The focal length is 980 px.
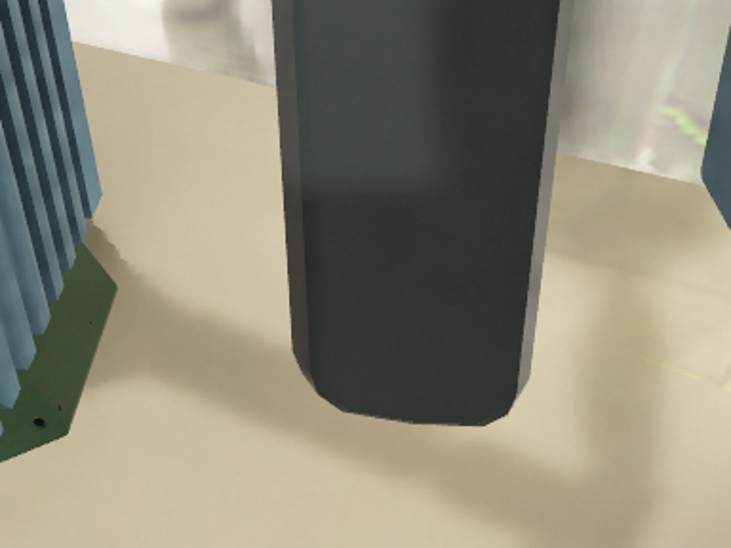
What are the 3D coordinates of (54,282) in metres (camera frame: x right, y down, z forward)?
(-0.024, 0.001, 0.074)

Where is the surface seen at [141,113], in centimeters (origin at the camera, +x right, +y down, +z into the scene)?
(-20.3, -14.6, 88.8)

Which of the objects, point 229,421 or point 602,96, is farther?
point 229,421

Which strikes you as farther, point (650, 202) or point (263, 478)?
point (263, 478)

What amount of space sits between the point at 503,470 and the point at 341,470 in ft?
0.616

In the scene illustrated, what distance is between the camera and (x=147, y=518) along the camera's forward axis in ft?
3.919

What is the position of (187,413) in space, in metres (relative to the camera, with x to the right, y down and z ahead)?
(-0.199, 0.157, 1.097)

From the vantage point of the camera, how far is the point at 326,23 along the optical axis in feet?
0.367

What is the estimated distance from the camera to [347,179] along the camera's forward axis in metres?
0.123

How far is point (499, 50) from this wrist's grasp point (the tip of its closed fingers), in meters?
0.036

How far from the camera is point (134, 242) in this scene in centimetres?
96.7

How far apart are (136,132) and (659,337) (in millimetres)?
570

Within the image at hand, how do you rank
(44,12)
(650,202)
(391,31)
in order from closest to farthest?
(44,12) → (391,31) → (650,202)

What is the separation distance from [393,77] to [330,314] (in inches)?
1.41

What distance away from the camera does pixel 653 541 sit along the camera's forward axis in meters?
1.217

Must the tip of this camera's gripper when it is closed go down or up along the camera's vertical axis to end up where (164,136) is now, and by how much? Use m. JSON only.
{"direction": "up", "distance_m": 0.110}

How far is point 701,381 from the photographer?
1.071m

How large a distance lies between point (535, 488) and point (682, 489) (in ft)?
0.562

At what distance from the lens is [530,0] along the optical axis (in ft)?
0.362

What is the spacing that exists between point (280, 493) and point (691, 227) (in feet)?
1.830

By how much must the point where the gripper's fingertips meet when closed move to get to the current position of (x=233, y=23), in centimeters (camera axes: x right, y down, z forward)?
(-1.9, -1.4, 4.3)

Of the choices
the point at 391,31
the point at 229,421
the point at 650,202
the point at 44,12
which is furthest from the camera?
the point at 229,421

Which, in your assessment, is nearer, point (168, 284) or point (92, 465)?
point (168, 284)

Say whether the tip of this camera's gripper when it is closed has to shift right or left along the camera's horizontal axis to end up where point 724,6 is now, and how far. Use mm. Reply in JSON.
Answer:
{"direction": "right", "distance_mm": 42}

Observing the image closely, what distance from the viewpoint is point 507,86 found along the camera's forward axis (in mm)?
116

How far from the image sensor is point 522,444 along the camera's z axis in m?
1.124

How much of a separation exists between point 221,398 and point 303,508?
196 millimetres
